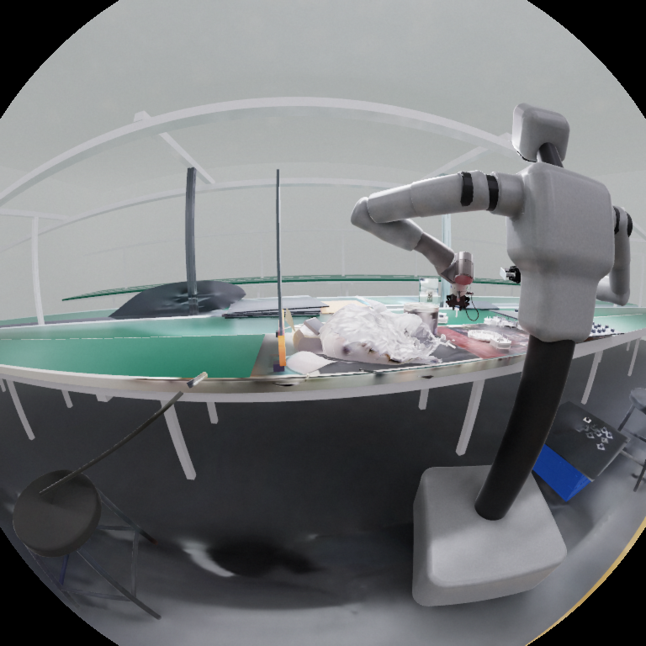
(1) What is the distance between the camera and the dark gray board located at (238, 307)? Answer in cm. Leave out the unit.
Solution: 136
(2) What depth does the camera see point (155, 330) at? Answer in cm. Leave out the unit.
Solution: 103
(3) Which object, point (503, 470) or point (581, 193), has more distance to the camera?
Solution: point (503, 470)
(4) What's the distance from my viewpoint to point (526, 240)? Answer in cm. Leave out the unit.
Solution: 41
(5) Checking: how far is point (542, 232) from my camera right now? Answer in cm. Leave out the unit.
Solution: 36
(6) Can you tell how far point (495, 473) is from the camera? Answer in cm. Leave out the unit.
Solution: 55
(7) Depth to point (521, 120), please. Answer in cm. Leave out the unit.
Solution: 37
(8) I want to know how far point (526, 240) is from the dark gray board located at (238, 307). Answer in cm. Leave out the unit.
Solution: 129
